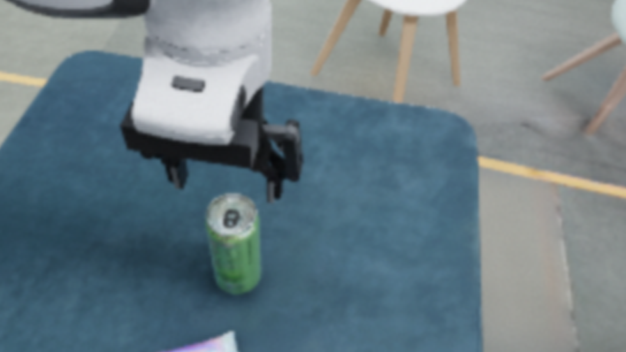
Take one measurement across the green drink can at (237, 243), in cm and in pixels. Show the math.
Actual size ≈ 5.5 cm
Edges: (209, 243), (259, 243)
Apparent size = 259 − 209 = 50 px
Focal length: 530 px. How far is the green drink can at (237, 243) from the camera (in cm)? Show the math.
Distance from the camera = focal length × actual size / apparent size = 530 × 5.5 / 50 = 58.3 cm
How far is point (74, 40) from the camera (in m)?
2.00
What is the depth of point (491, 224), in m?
1.75
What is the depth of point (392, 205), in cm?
79.4
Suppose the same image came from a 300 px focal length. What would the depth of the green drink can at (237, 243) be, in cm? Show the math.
Distance from the camera = focal length × actual size / apparent size = 300 × 5.5 / 50 = 33.0 cm
